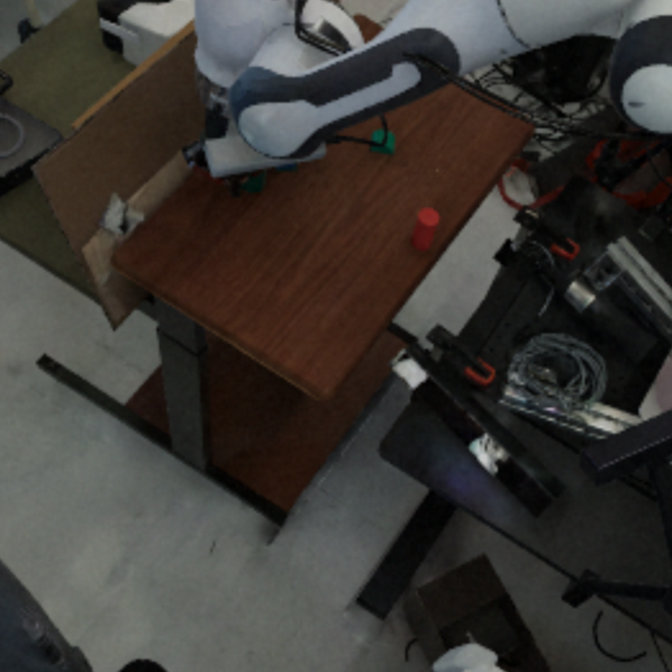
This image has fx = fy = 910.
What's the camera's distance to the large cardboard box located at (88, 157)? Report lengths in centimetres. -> 118
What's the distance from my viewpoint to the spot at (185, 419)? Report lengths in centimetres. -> 168
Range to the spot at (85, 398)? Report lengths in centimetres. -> 193
